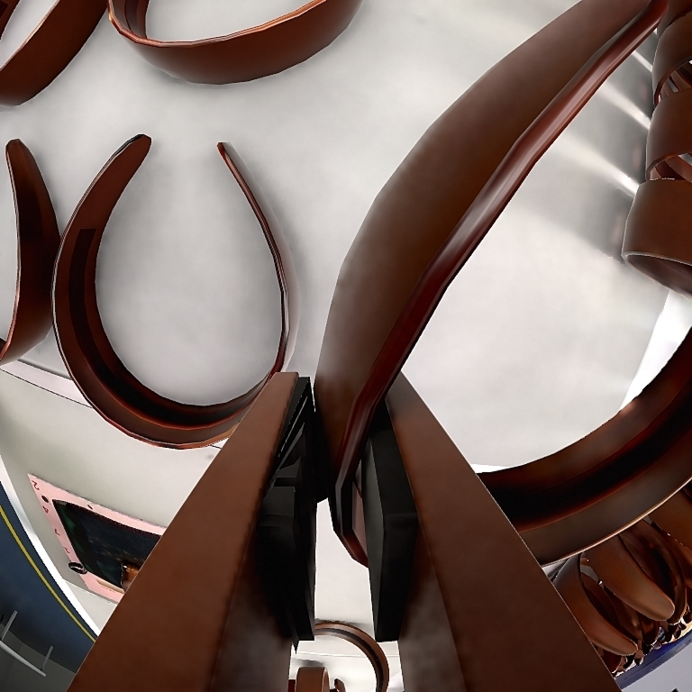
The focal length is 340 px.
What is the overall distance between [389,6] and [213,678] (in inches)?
8.93

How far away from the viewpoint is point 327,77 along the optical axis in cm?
13.4

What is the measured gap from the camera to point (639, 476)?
8.6 cm

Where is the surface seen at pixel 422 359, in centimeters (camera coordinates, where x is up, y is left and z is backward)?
(-0.8, -4.3, -18.9)

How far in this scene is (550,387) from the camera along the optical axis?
19.9 centimetres

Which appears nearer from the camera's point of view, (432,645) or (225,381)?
(432,645)

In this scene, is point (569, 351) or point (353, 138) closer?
point (353, 138)

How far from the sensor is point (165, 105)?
133 millimetres

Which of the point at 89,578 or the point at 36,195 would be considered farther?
the point at 89,578

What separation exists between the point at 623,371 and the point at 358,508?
0.809 feet

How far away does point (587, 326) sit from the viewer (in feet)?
0.607

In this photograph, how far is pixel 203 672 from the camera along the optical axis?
12 millimetres

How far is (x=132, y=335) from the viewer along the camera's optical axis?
17.7cm

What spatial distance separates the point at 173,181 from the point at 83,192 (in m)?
0.064

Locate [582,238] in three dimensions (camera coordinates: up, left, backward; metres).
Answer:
(0.064, -0.142, -0.165)

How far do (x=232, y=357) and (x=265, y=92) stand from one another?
14.3 cm

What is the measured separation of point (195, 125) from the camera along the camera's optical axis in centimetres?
13.9
